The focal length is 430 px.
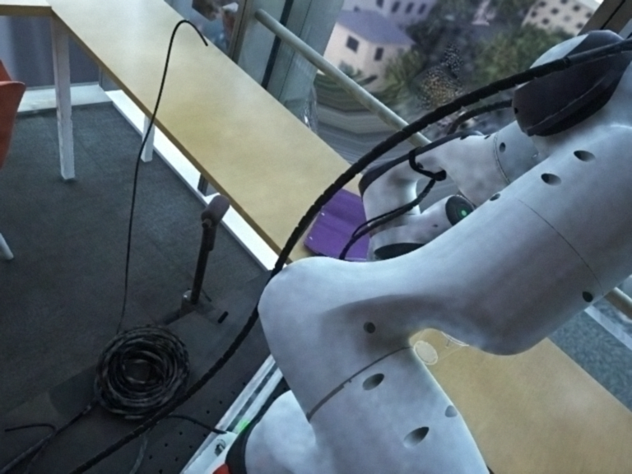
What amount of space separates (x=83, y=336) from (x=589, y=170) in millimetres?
1548

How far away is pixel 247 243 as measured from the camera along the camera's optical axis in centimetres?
197.2

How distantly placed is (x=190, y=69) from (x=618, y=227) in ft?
4.614

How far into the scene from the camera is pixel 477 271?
31.1 centimetres

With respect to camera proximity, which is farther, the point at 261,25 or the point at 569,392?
the point at 261,25

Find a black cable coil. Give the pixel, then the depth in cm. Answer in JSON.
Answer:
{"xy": [161, 344], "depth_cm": 74.0}

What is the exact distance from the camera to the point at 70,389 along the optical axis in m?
0.655

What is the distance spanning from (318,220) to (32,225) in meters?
1.235

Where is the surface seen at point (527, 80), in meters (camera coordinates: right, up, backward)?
(0.148, 0.110, -0.302)

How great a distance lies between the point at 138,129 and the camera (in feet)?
7.398

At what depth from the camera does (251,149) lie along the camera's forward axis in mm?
1240

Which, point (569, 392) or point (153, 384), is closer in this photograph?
point (153, 384)

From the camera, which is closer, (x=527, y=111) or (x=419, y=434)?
(x=419, y=434)

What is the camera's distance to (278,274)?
1.302 feet

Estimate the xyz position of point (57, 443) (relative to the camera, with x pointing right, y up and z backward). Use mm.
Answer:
(-362, -290, -604)

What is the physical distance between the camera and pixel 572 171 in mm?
308

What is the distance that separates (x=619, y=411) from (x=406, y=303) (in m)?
1.043

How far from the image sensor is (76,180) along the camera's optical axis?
1895 millimetres
